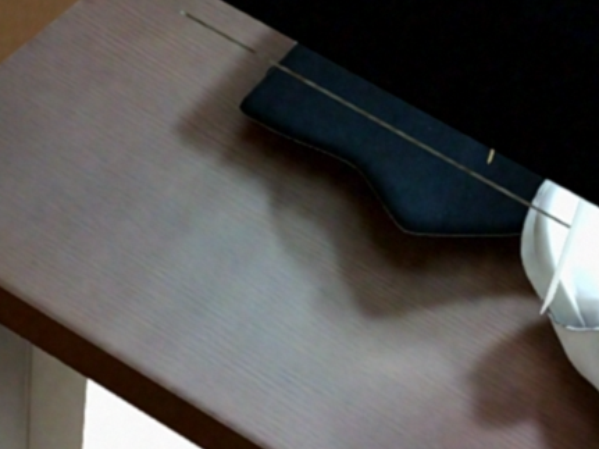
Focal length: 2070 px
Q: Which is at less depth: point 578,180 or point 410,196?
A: point 578,180
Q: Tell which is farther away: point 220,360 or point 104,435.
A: point 104,435
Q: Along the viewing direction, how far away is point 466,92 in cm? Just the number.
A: 31.3
